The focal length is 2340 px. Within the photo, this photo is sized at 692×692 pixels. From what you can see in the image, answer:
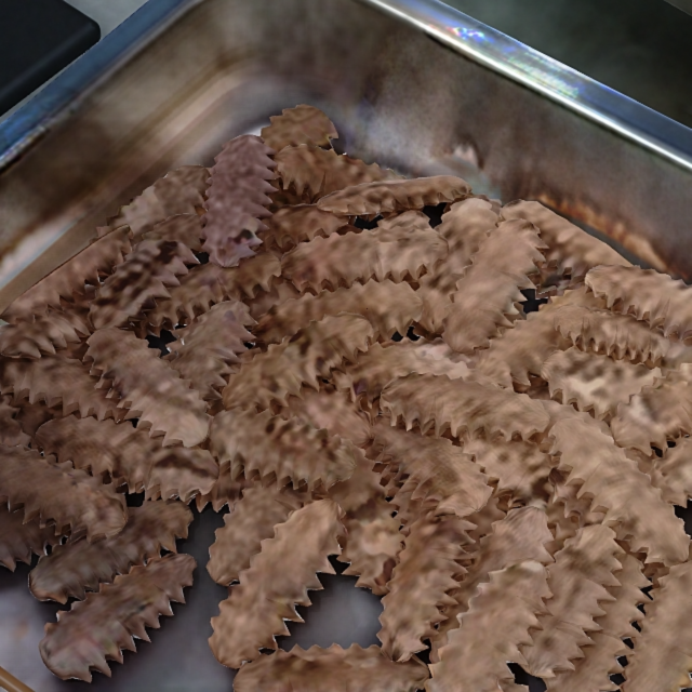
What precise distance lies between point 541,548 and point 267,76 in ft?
0.557

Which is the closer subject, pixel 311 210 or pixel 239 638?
pixel 239 638

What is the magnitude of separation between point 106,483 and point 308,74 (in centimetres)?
13.8

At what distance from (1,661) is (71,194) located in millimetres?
128

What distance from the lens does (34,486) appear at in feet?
1.858

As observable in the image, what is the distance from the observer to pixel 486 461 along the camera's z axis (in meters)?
0.563

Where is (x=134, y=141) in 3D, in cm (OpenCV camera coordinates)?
(-5.6, -5.4, 62.0)

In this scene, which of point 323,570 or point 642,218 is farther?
point 642,218

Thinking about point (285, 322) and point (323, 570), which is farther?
point (285, 322)

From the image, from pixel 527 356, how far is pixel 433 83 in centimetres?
8.3

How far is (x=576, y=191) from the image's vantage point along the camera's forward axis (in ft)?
1.990

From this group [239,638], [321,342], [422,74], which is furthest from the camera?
[422,74]

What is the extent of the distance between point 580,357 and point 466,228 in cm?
5.1

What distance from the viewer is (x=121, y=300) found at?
0.596 m

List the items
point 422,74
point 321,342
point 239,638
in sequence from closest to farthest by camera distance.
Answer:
point 239,638, point 321,342, point 422,74

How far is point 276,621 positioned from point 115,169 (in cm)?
13.9

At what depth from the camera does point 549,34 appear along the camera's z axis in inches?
44.67

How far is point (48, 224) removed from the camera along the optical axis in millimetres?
604

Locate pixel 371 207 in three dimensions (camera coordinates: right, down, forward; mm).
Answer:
(7, -36, 612)

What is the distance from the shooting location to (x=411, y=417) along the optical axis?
568mm

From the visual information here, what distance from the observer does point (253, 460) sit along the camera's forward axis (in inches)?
22.19

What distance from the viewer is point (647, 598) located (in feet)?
1.779

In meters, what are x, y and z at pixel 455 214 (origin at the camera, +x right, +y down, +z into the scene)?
(0.029, -0.034, 0.614)
